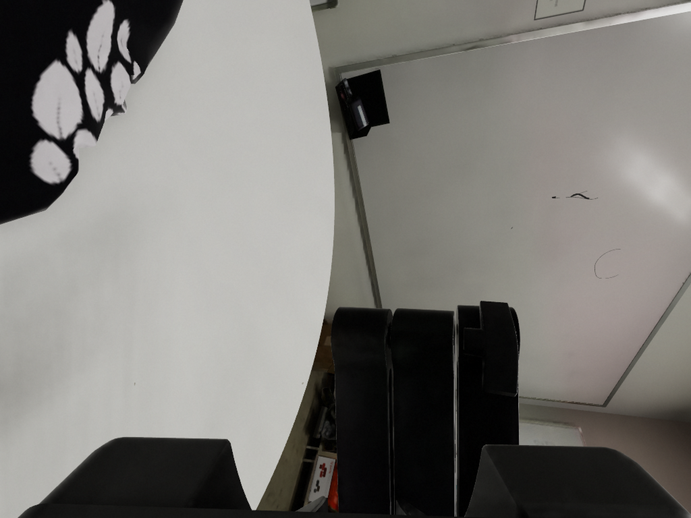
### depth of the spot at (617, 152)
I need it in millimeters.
About 1198 mm.

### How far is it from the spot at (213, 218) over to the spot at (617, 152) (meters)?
Estimated: 1.511 m.

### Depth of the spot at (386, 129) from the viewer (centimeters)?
Somewhere near 132.8 cm.

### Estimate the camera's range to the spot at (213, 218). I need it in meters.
The depth is 0.307 m.

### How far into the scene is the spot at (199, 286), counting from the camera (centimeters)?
That's 28.9 cm.

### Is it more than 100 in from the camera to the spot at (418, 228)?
Nope

